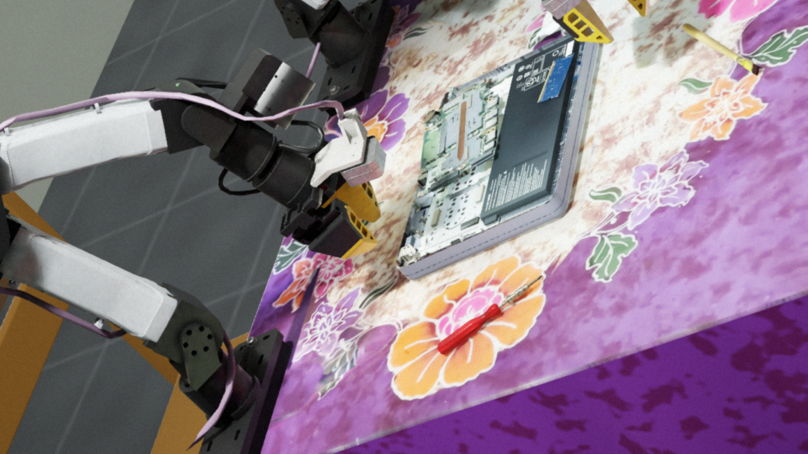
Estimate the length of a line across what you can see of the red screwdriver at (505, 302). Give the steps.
Real span: about 13.0 cm
Edges: (439, 351), (542, 275)
Apparent span = sqrt((542 - 439)^2 + (351 - 275)^2) = 128 px
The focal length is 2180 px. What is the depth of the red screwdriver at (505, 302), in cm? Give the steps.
Distance = focal length * real span / apparent span = 2180 * 13.0 / 128 = 221.4 cm
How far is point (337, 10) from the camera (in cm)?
277.9
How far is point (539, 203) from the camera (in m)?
2.25
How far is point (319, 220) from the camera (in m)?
2.30
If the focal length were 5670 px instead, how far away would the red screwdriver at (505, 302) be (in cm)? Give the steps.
Distance = focal length * real span / apparent span = 5670 * 13.0 / 128 = 575.9 cm
